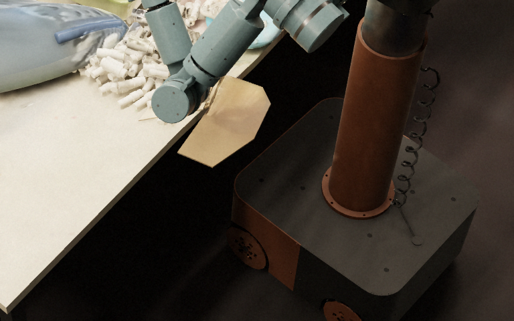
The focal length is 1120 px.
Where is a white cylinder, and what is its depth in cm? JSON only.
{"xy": [102, 53], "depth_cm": 245.9}
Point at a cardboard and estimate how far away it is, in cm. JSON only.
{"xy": [237, 116], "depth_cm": 245.8}
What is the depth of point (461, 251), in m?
3.177
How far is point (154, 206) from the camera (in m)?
3.208
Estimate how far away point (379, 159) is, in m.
2.706
